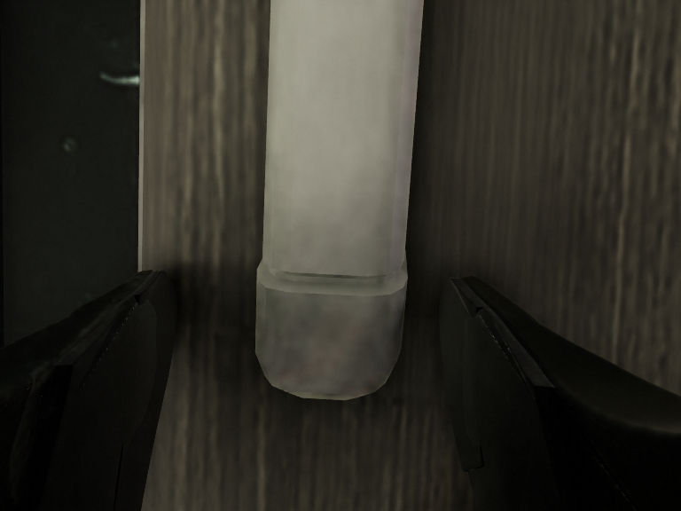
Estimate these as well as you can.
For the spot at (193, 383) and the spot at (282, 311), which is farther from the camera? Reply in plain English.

I'd go with the spot at (193, 383).

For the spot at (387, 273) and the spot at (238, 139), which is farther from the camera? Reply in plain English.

I'd go with the spot at (238, 139).

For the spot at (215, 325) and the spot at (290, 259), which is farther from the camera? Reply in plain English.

I'd go with the spot at (215, 325).

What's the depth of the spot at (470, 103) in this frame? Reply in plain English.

About 15.2 centimeters from the camera.

